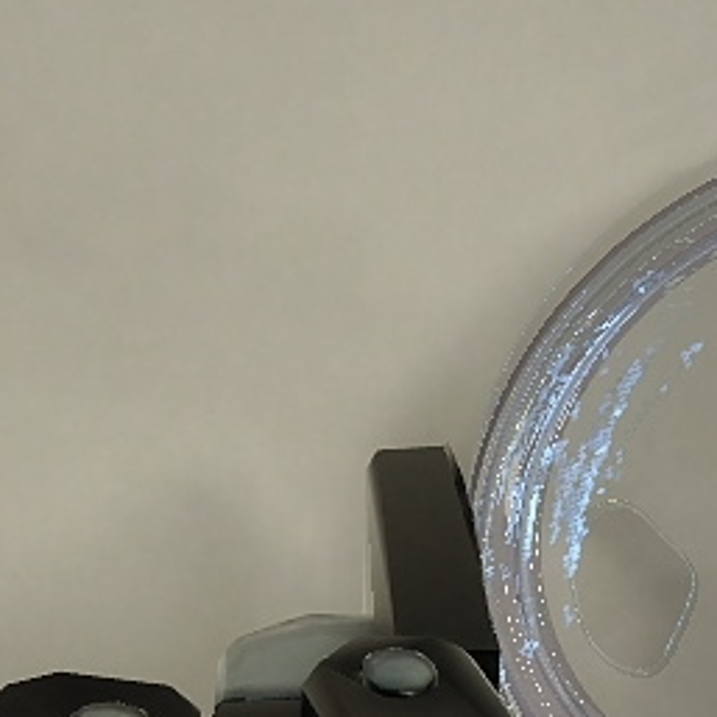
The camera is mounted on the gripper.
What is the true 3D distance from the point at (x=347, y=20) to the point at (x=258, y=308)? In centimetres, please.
2.8 cm

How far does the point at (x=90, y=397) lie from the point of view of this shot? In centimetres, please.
19.2 cm

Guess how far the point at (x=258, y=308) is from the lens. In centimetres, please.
19.0 cm

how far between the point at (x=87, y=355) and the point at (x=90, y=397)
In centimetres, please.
0.4 cm

